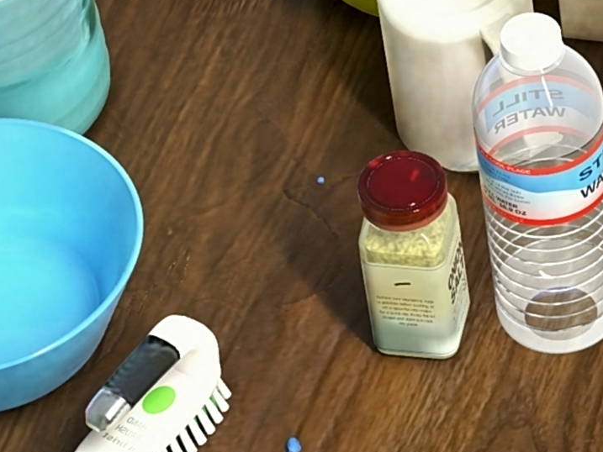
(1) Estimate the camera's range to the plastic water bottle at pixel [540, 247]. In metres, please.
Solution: The depth is 2.01 m.
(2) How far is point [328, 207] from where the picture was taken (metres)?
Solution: About 2.16 m from the camera.
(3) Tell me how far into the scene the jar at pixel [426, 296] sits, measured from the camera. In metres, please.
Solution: About 2.04 m from the camera.
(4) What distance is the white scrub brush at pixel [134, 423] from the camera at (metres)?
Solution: 2.04 m or so.
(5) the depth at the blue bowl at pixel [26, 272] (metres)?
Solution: I'd say 2.15 m.
